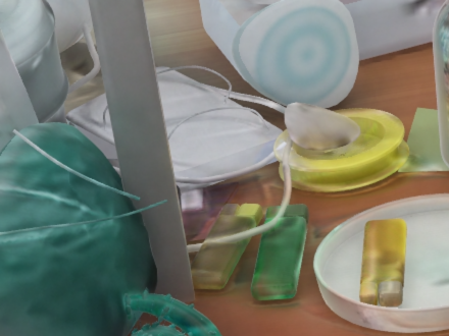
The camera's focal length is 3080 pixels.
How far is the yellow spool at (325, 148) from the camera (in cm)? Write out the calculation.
Physical size ≈ 7.2 cm
Edges: (274, 144), (407, 156)
Size in pixels = √((407 - 274)² + (156 - 144)²) = 134 px
Depth = focal length × physical size / size in pixels = 3080 × 7.2 / 134 = 165.5 cm
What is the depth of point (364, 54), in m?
1.753
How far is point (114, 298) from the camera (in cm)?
149.5
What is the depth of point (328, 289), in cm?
151.0
